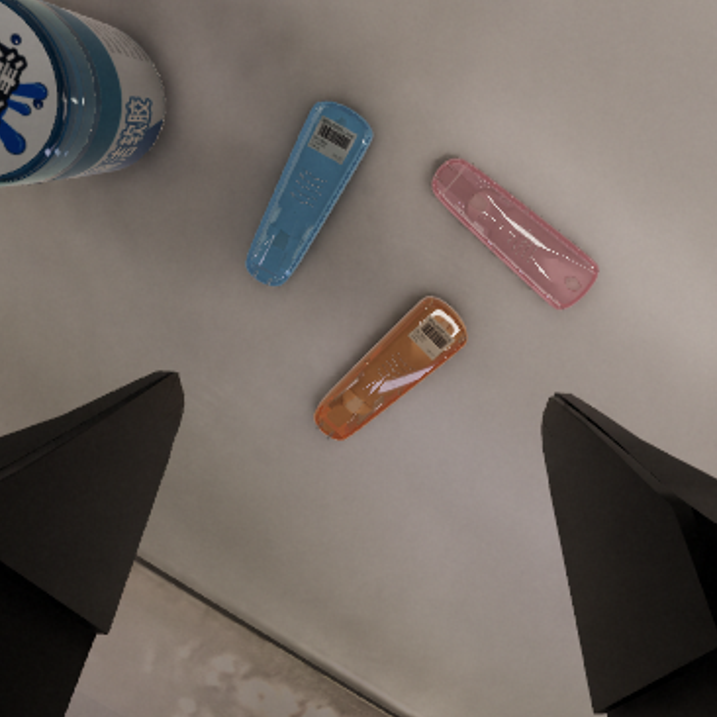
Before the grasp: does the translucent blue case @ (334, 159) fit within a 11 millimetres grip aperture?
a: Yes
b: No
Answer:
b: No
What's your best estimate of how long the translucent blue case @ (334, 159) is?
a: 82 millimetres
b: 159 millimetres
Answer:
a: 82 millimetres
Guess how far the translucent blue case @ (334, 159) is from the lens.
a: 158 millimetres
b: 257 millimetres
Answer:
b: 257 millimetres
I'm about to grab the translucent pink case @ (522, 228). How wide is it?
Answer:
26 millimetres
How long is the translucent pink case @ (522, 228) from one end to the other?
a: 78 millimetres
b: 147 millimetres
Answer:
a: 78 millimetres
